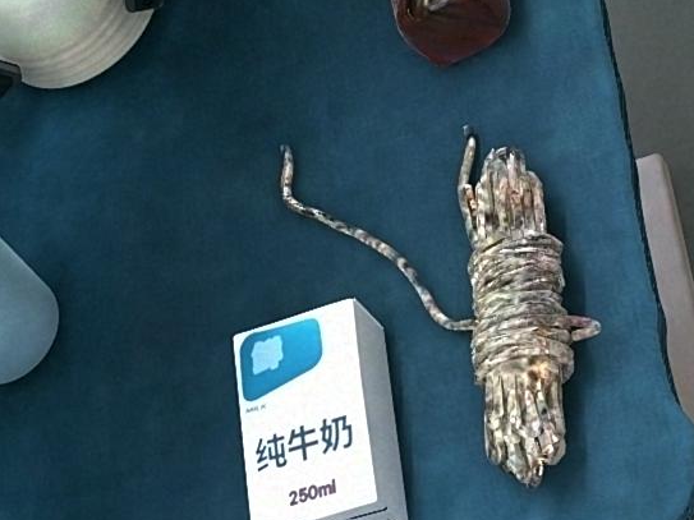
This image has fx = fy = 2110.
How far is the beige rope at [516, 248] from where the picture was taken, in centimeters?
99.3cm
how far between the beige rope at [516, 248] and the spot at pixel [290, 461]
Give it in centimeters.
14.7cm
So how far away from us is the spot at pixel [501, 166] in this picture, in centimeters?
102.4cm
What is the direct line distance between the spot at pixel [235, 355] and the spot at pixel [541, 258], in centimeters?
15.9cm
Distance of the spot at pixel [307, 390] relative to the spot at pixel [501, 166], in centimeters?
14.4cm
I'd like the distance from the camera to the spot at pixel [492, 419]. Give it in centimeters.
96.6cm
